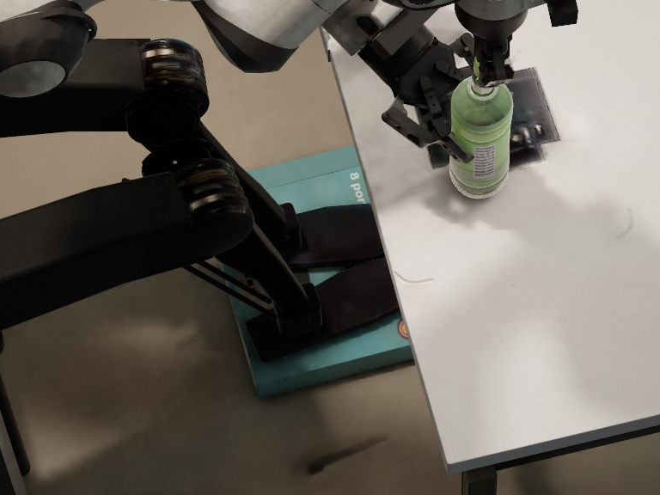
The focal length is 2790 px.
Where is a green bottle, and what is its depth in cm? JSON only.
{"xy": [478, 108], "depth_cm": 296.4}
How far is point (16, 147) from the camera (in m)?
4.058
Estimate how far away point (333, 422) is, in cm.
383.8
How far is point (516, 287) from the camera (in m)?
3.078
